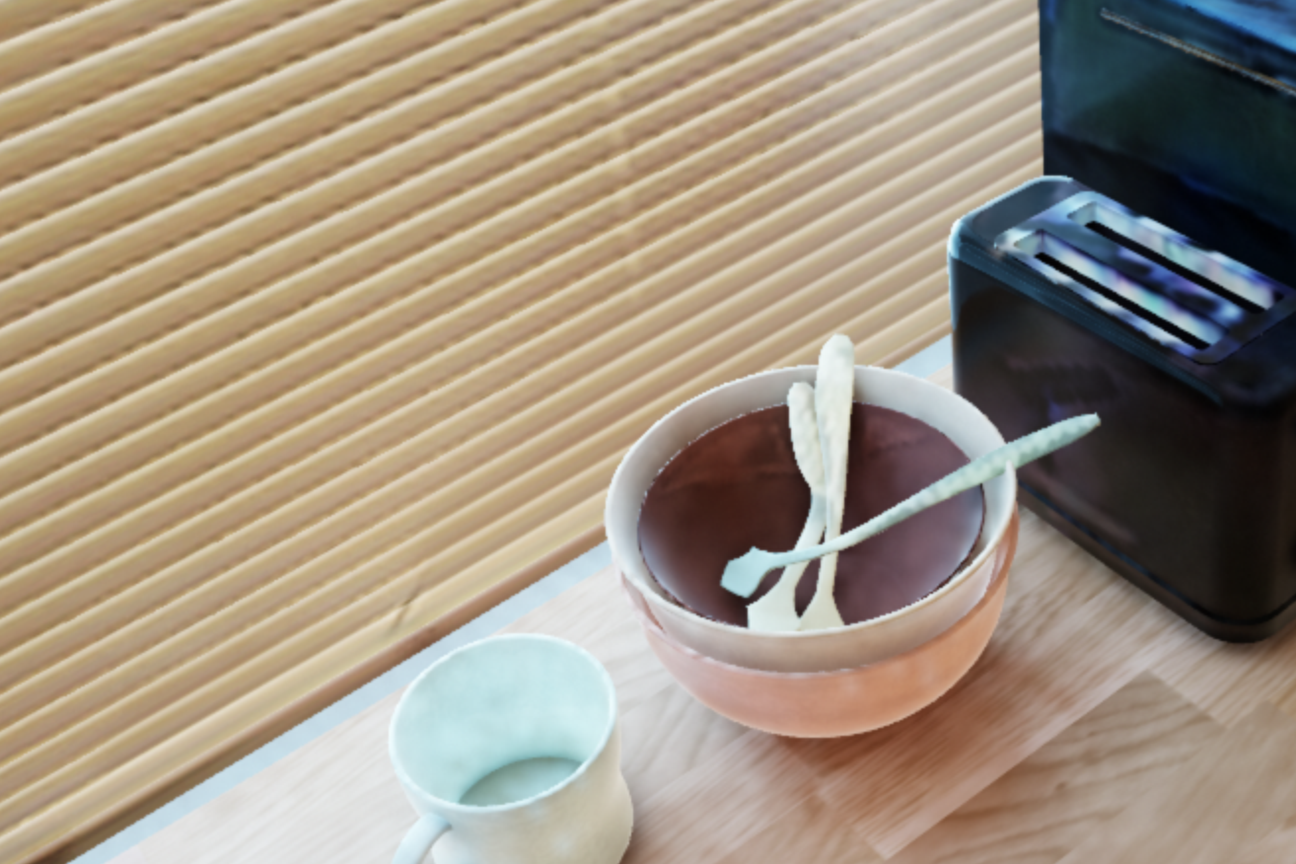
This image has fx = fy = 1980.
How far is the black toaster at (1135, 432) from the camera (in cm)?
102.4
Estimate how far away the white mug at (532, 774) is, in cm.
86.2
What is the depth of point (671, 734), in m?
0.957
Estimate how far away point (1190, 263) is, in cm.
97.0
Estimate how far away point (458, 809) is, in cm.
83.3
